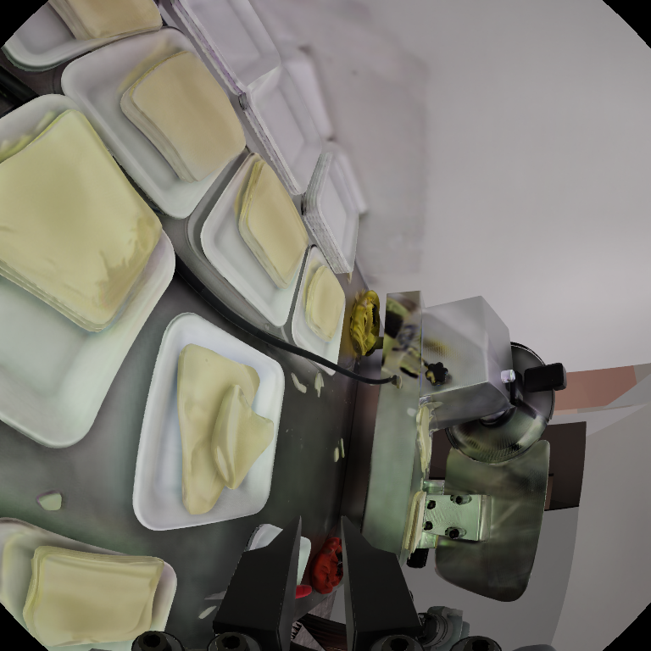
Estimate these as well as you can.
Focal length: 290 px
Input: is the black power cord seen at (275, 342) on the gripper's right side
Output: No
Input: Compute the x-y correction (end-effector frame, no approach) needed to point the gripper at the cheese portion seen at (277, 249). (in inches) Leave out the unit. Use signs: + is right and up.
Output: (-1.9, 6.4)
Input: Figure out the three-component gripper-frame offset to the cheese offcut slice seen at (206, 393). (in inches) Leave out the unit. Count right and up and forward as positive.
Output: (-3.4, 1.1, 4.2)
Input: Along the approach direction, how far is the black power cord seen at (275, 342) past the fingertips? (in inches) Leave out the unit.
Output: 7.5
